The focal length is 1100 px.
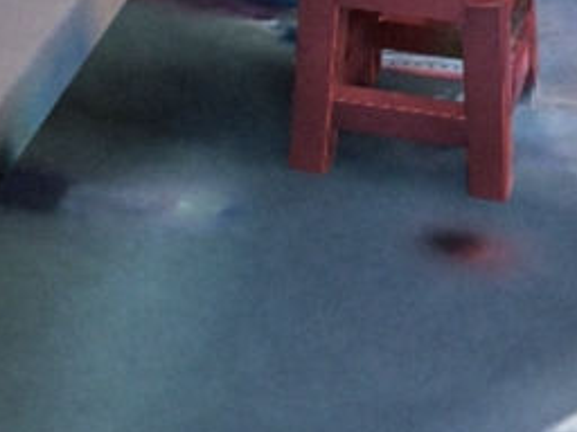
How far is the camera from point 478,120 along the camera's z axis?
1540 millimetres

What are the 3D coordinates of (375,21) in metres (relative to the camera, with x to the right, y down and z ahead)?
(0.142, -0.315, 1.800)

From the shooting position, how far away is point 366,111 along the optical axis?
1601mm

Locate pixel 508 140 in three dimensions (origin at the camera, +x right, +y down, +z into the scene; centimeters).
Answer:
(31.4, -10.9, 156.0)

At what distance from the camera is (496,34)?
146.9 centimetres

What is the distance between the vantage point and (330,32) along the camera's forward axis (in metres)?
1.552

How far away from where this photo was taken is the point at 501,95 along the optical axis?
4.953 feet

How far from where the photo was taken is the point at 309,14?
1549 mm

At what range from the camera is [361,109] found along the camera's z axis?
1.601m

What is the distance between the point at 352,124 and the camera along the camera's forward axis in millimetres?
1622

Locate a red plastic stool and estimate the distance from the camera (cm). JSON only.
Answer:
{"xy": [341, 50], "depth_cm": 159.7}

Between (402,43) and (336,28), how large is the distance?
29.3 cm
